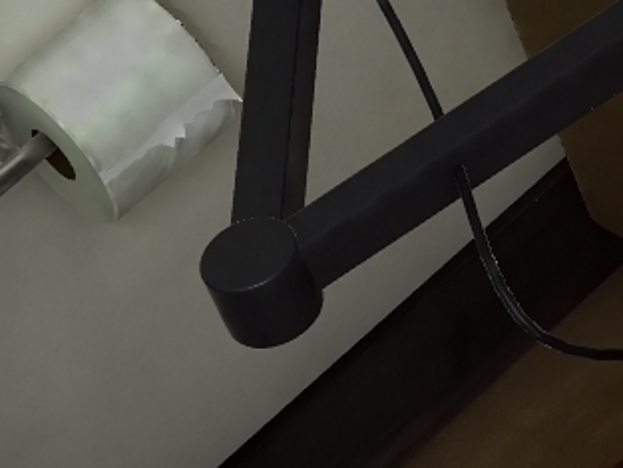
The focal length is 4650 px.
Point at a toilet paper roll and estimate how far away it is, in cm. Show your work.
Position in the image: (88, 90)
Opposite edges: (57, 34), (173, 173)
Span in pixels = sqrt((173 - 57)**2 + (173 - 34)**2) = 181 px
Real span ~ 11.8 cm
Depth = focal length * real span / span in pixels = 4650 * 11.8 / 181 = 303.1 cm
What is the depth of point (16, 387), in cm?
318.3
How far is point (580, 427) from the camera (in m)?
3.394
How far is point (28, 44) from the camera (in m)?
3.086
